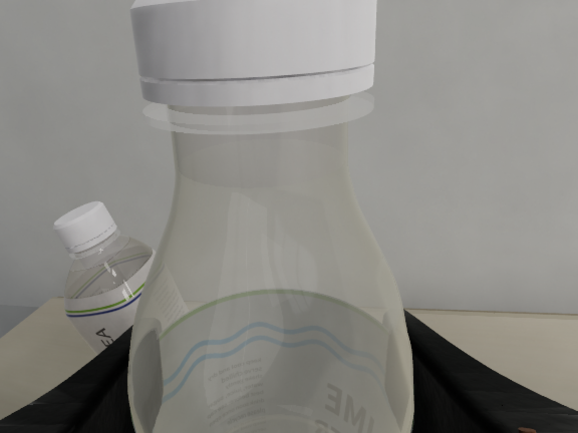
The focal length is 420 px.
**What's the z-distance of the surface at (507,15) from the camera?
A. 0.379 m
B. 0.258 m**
B

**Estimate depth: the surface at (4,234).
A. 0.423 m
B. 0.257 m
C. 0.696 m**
C

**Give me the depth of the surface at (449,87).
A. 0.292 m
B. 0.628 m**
A

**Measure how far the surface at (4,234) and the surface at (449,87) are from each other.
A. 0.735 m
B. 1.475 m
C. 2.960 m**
A

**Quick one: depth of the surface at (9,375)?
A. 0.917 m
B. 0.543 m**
B

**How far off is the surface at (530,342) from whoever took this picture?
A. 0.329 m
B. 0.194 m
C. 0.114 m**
A

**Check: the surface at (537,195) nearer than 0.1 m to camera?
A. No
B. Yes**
A

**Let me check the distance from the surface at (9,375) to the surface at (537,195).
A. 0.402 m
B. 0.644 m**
B

